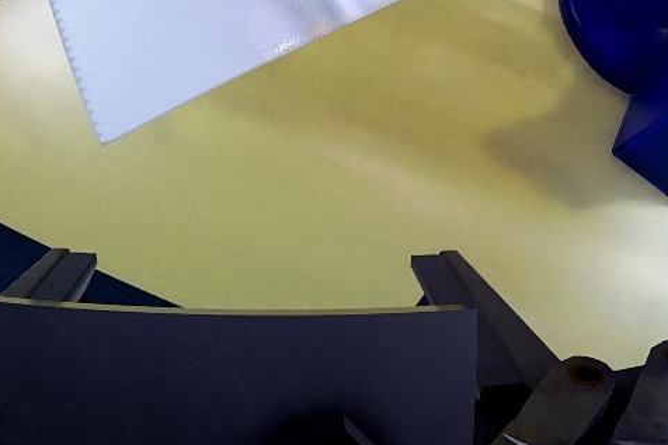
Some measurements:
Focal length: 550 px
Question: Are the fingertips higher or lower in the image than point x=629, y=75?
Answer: Lower

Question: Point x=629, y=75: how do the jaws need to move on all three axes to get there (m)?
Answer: Right: 0.226 m, up: 0.045 m, forward: 0.162 m

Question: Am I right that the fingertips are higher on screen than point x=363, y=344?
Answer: Yes

